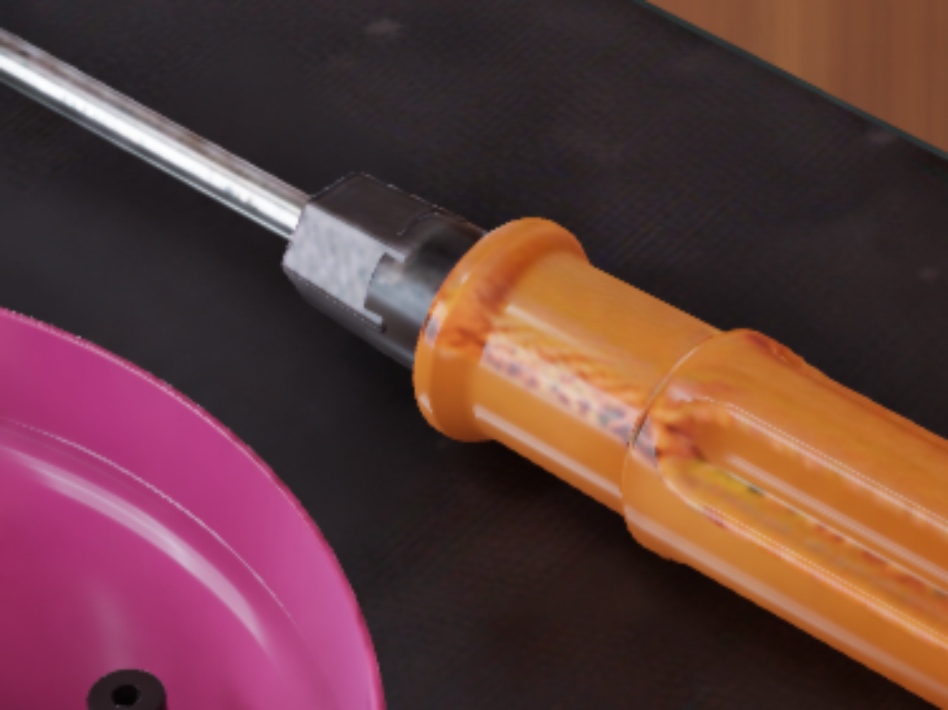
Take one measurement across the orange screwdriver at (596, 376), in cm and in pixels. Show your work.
Actual span ≈ 1.8 cm
Edges: (546, 469), (644, 290)
Span in the image = √((644 - 546)² + (469 - 290)²) = 204 px
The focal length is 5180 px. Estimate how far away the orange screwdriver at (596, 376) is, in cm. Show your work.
Distance = focal length · actual span / span in the image = 5180 · 1.8 / 204 = 45.7 cm
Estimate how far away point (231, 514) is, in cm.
39.1
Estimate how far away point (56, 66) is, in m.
0.502
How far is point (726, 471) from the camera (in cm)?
44.9
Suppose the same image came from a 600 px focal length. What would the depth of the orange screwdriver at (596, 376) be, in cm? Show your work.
Distance = focal length · actual span / span in the image = 600 · 1.8 / 204 = 5.3 cm
